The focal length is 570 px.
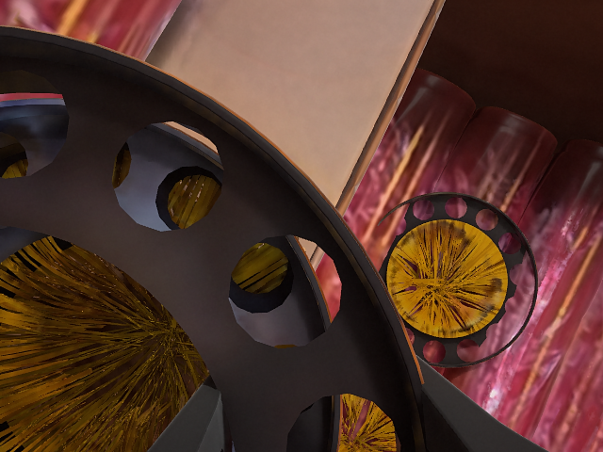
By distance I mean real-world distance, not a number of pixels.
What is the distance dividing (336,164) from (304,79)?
5.4 cm

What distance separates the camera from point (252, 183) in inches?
4.14

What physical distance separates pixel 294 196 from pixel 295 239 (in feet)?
0.17

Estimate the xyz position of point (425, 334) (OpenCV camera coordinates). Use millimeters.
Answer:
(114, 100, 525)

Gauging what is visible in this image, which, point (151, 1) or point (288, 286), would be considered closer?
point (288, 286)

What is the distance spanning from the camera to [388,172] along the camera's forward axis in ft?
1.78

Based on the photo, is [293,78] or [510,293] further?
[510,293]

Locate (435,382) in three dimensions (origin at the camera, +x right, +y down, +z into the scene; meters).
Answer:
(0.022, 0.026, 0.094)

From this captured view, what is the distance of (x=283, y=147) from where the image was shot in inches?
13.14

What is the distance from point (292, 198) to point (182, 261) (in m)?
0.02

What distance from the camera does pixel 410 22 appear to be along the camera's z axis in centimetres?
34.2

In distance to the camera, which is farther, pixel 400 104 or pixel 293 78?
pixel 400 104

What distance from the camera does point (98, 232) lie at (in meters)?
0.10

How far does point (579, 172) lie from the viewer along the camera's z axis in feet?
1.72

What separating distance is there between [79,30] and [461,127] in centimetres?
39.5

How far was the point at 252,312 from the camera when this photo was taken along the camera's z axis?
19.6 centimetres

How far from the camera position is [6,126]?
0.554ft
